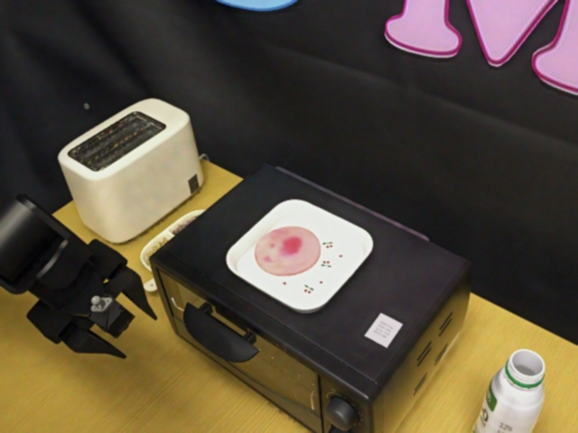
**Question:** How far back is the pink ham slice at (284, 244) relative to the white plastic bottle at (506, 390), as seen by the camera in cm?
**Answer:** 11.9 cm, approximately.

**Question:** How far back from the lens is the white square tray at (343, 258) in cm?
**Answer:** Roughly 76.4 cm from the viewpoint.

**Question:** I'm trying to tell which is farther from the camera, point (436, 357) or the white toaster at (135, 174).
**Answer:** The white toaster at (135, 174) is further away.

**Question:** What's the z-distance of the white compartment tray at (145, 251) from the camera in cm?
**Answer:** It's roughly 105.2 cm from the lens.

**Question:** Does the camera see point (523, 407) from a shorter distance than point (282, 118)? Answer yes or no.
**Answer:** Yes.

